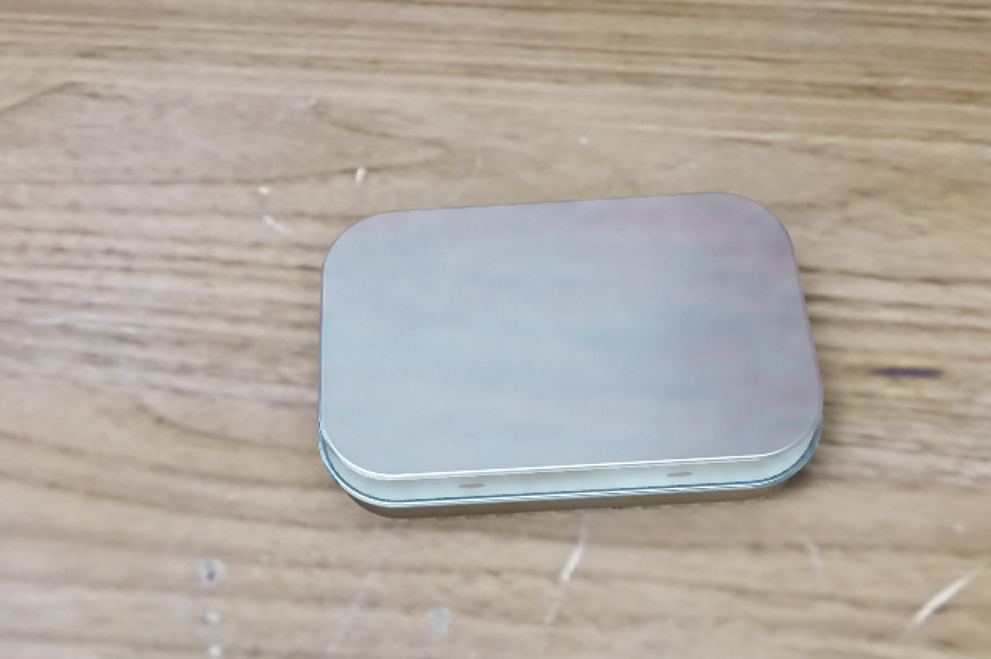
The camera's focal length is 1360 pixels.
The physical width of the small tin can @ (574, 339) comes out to 6 cm.
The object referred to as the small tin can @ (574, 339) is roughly 10 cm long.
